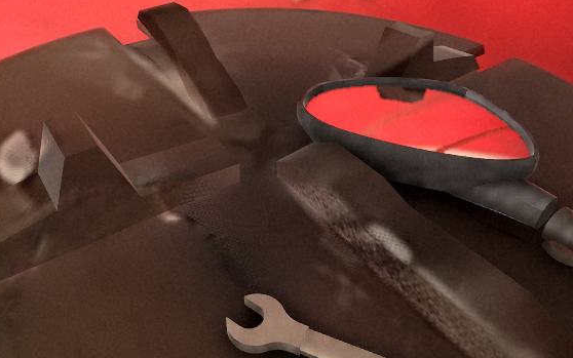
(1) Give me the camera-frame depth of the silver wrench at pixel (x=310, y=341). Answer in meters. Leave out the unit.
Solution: 0.198
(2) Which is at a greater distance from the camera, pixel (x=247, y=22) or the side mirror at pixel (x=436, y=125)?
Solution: pixel (x=247, y=22)
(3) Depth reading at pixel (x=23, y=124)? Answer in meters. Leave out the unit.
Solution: 0.333
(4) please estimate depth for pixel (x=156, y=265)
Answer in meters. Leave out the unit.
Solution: 0.236
